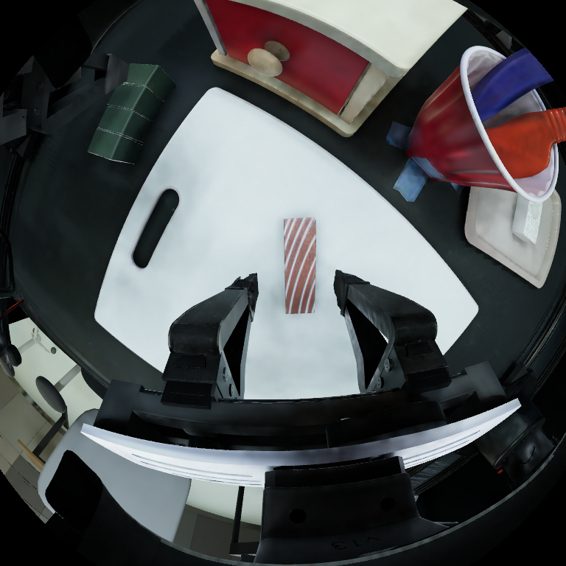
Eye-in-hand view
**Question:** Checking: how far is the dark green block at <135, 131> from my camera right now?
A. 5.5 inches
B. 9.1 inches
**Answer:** A

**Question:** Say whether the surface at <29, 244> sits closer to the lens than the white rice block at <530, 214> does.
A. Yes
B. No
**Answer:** B

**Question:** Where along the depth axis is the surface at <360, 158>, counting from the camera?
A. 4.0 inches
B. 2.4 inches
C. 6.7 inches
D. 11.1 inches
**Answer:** C

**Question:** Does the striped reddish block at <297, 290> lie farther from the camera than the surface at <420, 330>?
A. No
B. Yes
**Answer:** B

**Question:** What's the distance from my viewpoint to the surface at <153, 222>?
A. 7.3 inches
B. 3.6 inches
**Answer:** A

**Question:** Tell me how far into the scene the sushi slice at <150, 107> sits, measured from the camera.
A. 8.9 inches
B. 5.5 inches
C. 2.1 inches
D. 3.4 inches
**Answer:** B

